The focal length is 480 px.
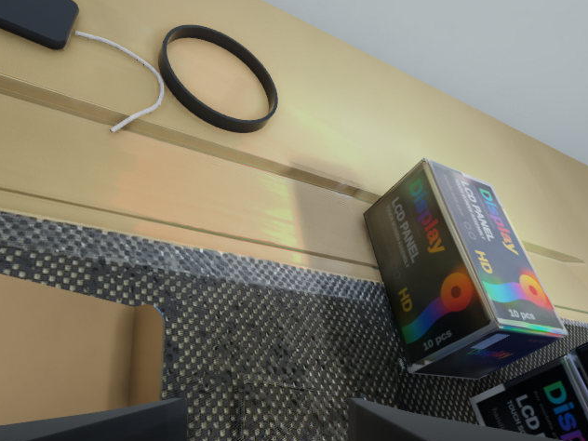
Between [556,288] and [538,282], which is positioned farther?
[556,288]

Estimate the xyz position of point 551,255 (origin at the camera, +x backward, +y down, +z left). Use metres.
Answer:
(-0.777, 0.057, -0.420)

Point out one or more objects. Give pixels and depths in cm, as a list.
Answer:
- white cable (139, 114): 43.5 cm
- black band (181, 32): 53.9 cm

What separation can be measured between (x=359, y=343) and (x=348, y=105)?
0.373 m

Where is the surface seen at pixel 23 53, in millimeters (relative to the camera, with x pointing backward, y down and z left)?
(-410, -140, 227)

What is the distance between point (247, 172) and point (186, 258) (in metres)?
0.147

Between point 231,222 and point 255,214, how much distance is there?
1.30 inches

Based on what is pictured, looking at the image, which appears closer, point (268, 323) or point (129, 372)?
point (129, 372)

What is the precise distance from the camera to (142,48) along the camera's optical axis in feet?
1.641

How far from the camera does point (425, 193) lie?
0.455 meters

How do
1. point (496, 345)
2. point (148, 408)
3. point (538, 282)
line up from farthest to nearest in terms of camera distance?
point (538, 282), point (496, 345), point (148, 408)

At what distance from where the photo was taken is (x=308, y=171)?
53.0 cm

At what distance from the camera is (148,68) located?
1.586ft

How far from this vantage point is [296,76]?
64.2 centimetres

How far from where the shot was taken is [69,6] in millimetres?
459

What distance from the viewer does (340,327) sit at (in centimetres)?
41.5

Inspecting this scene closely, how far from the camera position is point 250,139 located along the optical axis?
509mm

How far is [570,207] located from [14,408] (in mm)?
997
